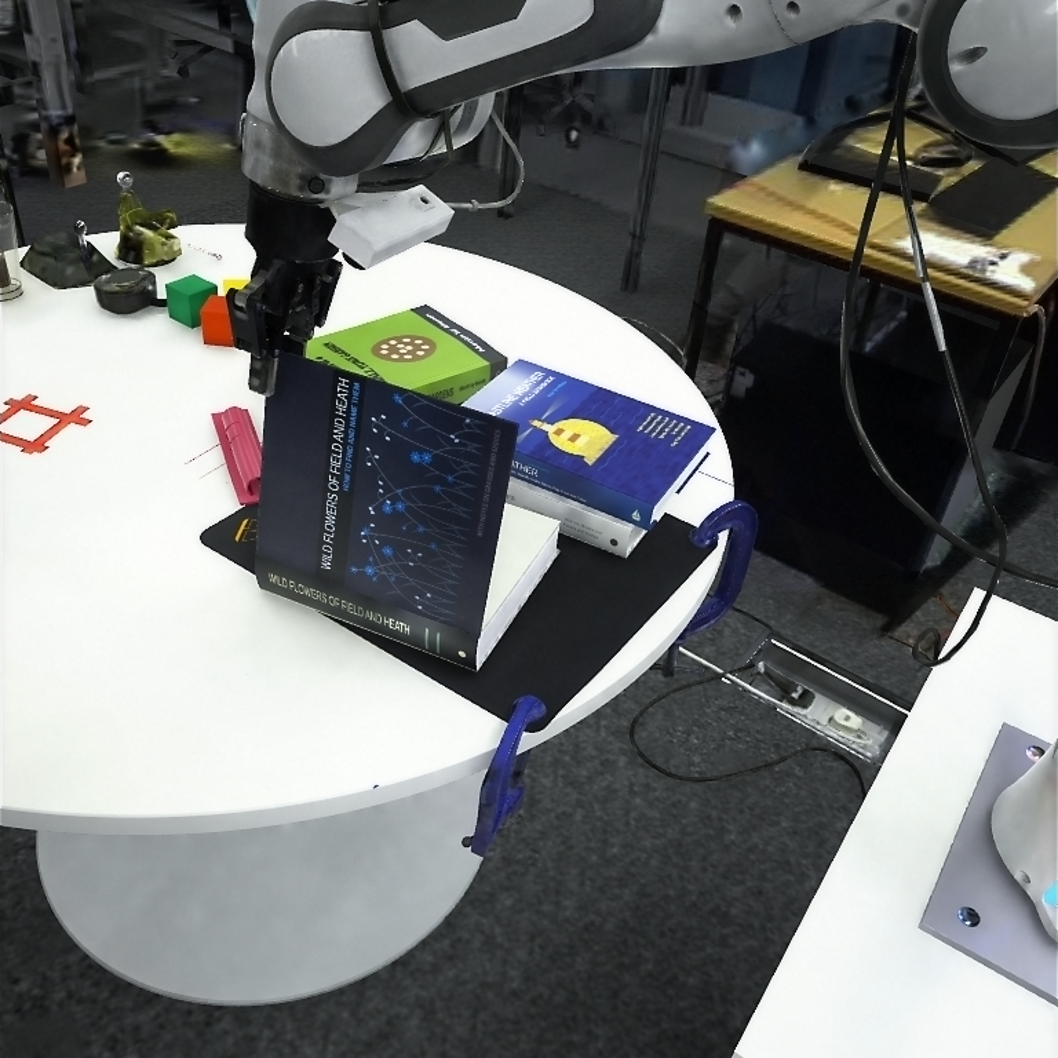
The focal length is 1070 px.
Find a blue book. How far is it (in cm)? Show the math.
Position in the image: (565, 419)
Edges: (466, 400), (688, 481)
Span in the image = sqrt((688 - 466)^2 + (481 - 400)^2) = 236 px
Physical span ≈ 26.7 cm
Depth = focal length * physical span / span in the image = 1070 * 26.7 / 236 = 121.1 cm
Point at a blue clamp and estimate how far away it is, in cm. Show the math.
Position in the image: (499, 802)
Edges: (483, 856), (538, 699)
Span in the image = sqrt((538 - 483)^2 + (856 - 699)^2) = 166 px
Physical span ≈ 15.0 cm
Depth = focal length * physical span / span in the image = 1070 * 15.0 / 166 = 96.7 cm
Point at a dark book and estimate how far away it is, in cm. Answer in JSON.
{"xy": [360, 533], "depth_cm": 95.7}
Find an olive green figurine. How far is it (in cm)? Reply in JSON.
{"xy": [138, 234], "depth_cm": 158.1}
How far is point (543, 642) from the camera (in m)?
1.022
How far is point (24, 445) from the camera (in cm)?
120.7
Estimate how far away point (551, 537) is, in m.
1.091
